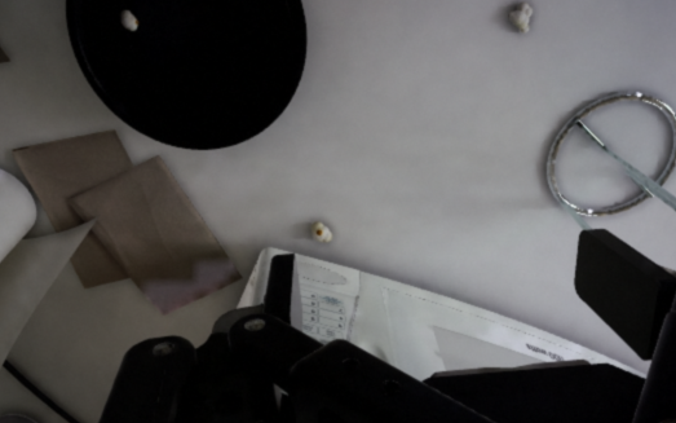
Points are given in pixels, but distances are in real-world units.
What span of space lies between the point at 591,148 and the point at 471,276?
0.593 ft

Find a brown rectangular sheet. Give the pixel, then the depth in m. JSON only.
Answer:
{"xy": [132, 203], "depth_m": 0.513}

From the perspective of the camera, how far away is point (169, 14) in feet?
1.423

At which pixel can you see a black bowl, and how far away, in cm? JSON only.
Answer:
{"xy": [229, 49], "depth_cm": 44.9}

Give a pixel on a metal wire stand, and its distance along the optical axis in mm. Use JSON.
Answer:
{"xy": [644, 184], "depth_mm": 484}

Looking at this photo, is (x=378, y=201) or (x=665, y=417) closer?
(x=665, y=417)

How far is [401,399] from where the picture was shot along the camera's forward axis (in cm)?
7.8

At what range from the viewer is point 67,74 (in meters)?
0.457

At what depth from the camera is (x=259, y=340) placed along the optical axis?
0.340 ft

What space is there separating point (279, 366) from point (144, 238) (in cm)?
47.7

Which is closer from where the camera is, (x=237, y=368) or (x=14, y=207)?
(x=237, y=368)

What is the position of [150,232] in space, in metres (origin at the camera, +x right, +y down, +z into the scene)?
(-0.195, 0.022, 0.529)

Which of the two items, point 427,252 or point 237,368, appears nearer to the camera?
point 237,368

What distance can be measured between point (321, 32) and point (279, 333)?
0.389m

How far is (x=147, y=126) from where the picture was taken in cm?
42.7

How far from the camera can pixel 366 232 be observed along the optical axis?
1.788 feet

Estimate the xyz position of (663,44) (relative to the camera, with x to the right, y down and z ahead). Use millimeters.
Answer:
(292, -149, 468)

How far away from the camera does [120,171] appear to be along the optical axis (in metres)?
0.499

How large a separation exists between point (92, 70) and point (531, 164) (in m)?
0.409

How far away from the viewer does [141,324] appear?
58.9 centimetres

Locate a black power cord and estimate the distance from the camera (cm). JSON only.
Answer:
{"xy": [73, 419], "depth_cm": 65.0}
